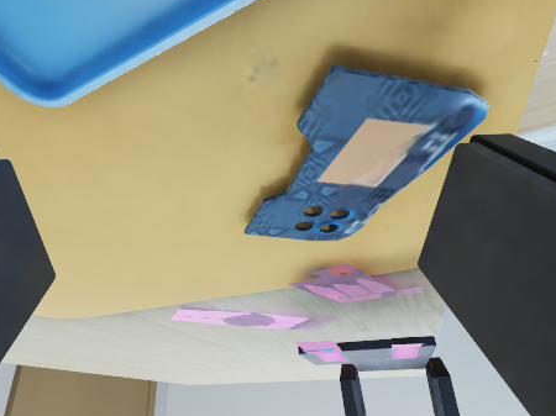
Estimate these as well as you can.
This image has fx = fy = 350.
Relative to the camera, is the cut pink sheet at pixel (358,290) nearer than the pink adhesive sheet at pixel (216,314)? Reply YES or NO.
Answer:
YES
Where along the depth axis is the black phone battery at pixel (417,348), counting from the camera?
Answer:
0.172 metres
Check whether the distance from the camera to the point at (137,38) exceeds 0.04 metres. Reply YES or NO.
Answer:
YES
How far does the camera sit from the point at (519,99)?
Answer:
0.099 metres
